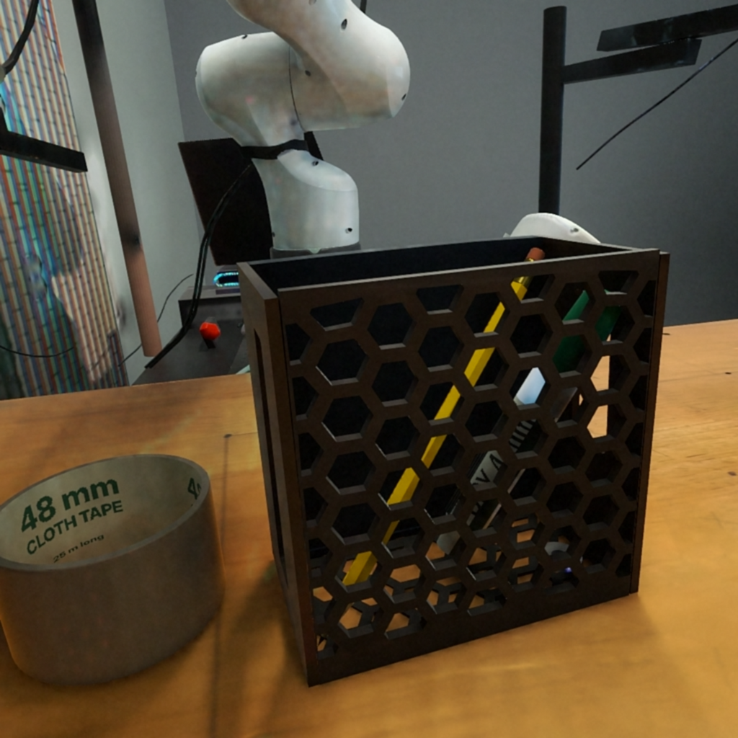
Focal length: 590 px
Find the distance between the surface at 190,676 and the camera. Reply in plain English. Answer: Roughly 0.207 meters from the viewpoint.
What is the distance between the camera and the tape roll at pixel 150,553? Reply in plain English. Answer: 0.202 meters.
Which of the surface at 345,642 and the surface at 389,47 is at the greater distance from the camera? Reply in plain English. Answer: The surface at 389,47 is more distant.
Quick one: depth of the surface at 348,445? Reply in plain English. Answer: The depth is 0.177 meters.
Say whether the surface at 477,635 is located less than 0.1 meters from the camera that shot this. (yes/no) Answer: no
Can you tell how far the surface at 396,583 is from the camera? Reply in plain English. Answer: Its depth is about 0.245 meters.
